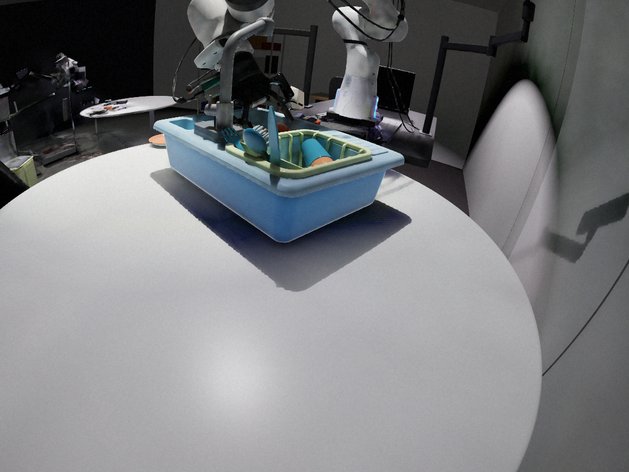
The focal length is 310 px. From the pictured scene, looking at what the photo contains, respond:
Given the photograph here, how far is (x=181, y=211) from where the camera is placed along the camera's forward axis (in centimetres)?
44.0

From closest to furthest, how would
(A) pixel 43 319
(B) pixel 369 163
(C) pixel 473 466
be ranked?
1. (C) pixel 473 466
2. (A) pixel 43 319
3. (B) pixel 369 163

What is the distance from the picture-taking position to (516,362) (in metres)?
0.271

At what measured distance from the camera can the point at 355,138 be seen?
535 millimetres

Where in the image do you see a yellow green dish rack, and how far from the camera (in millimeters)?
(294, 171), 337 millimeters

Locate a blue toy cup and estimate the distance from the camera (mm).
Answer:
(311, 150), 469 mm

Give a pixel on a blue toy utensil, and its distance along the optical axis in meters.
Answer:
(261, 139), 0.351 meters

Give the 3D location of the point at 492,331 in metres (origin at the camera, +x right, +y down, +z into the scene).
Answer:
(0.205, 0.108, 0.310)

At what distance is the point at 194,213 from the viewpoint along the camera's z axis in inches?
17.35

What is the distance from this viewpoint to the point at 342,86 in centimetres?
97.4

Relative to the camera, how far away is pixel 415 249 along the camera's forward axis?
435 mm

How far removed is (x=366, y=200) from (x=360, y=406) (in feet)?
1.110

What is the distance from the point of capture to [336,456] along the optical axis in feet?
0.611

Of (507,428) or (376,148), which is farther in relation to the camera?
(376,148)

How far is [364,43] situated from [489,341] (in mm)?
952

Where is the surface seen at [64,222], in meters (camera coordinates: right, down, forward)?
(-0.382, -0.021, 0.372)

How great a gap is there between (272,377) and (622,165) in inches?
39.34

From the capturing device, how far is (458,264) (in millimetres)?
417

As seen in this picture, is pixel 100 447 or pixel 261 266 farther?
pixel 261 266

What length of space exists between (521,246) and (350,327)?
5.074 ft
